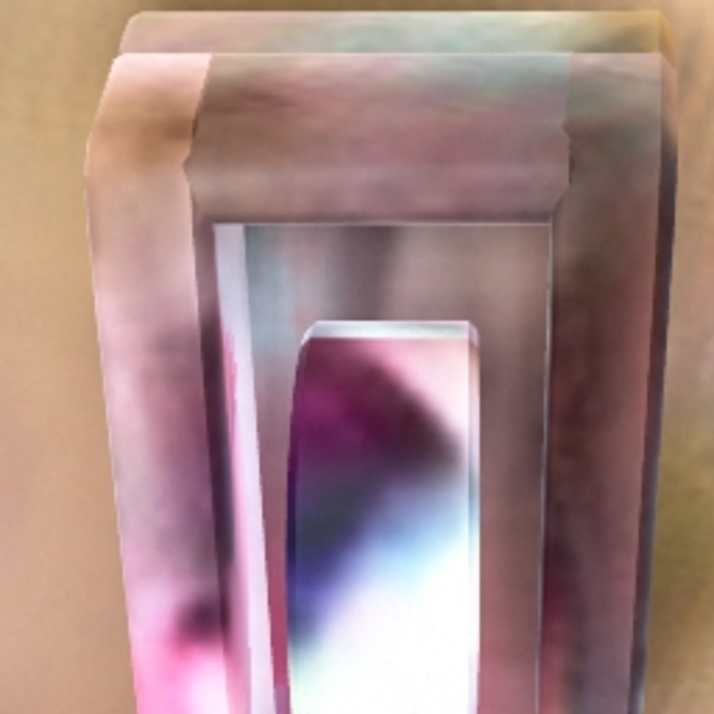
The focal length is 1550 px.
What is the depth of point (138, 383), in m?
0.14
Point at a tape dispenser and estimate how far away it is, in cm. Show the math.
Position in the image: (403, 709)
Opposite edges: (285, 549), (479, 549)
Span in the image = 479 - 285 = 194 px
Actual span ≈ 1.8 cm
Depth = focal length * actual span / span in the image = 1550 * 1.8 / 194 = 14.4 cm
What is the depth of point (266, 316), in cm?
18.0
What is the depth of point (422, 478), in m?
0.14
